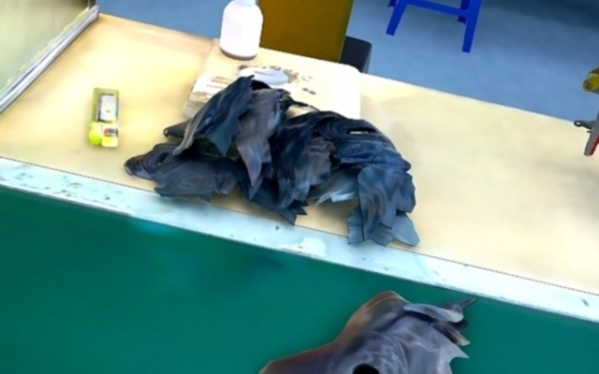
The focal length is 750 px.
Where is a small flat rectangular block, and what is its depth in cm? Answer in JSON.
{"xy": [100, 103], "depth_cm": 71.0}
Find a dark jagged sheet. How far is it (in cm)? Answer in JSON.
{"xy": [388, 191], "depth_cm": 63.7}
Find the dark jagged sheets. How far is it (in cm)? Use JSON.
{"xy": [223, 132], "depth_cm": 62.4}
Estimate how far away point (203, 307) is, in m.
0.54
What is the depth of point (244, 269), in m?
0.58
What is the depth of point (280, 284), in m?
0.57
